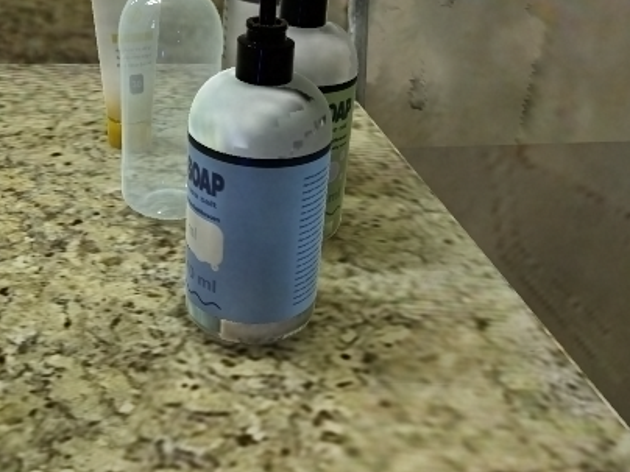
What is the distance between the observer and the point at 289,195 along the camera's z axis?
38.2cm

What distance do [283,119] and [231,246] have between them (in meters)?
0.065

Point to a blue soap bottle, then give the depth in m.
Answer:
[264,200], 0.380 m

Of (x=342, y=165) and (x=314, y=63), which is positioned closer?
(x=314, y=63)

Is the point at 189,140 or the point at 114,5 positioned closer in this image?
the point at 189,140

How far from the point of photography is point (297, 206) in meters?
0.388

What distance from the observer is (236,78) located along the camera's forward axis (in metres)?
0.380

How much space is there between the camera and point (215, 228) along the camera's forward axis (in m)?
0.391

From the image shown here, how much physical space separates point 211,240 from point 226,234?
10 mm

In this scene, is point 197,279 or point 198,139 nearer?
point 198,139

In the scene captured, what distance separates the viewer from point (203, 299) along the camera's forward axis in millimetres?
415

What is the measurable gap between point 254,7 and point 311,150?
0.578 feet

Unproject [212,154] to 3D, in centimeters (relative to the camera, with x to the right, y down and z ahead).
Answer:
(-4.5, -3.6, 37.5)

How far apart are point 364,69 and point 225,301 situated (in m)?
0.411

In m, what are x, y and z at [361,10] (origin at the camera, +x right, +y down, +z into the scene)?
(0.040, -0.198, 0.747)

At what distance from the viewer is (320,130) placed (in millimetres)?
380

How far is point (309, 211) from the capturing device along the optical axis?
395mm

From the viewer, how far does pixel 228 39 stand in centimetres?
53.9
